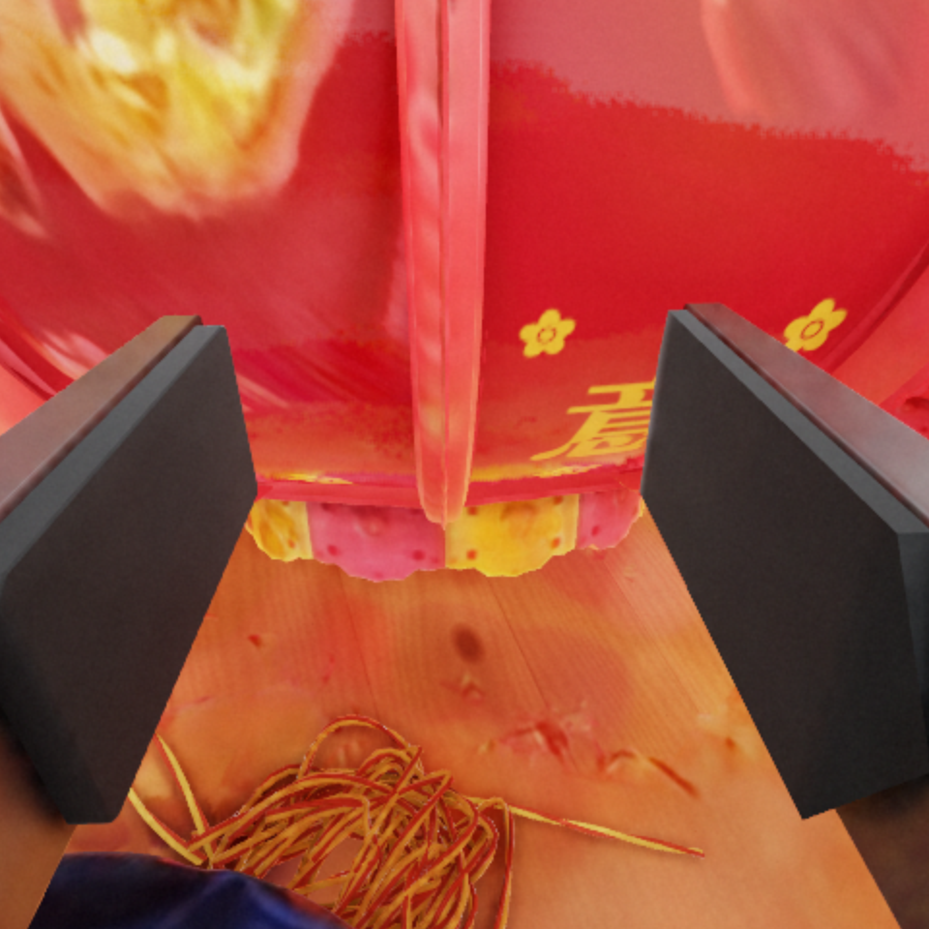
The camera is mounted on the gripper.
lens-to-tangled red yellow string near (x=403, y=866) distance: 0.286 m
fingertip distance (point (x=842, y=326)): 0.151 m
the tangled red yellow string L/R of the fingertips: Left
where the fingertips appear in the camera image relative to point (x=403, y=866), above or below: Above
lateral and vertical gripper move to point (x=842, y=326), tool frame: Right by 0.112 m, down by 0.025 m
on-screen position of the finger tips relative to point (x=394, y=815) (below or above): Above
